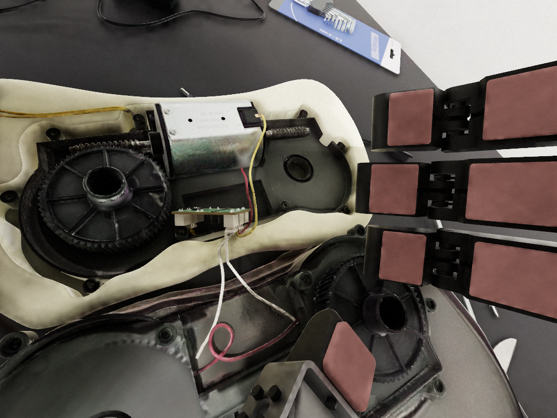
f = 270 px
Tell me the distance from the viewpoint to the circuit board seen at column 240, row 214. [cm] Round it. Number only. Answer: 16
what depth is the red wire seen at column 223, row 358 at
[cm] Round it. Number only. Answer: 13
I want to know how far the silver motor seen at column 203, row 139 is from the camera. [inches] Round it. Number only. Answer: 7
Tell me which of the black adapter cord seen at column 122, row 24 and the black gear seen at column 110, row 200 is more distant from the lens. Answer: black adapter cord
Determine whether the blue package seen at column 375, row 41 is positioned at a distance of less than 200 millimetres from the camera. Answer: No
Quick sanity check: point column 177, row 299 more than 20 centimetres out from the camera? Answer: No
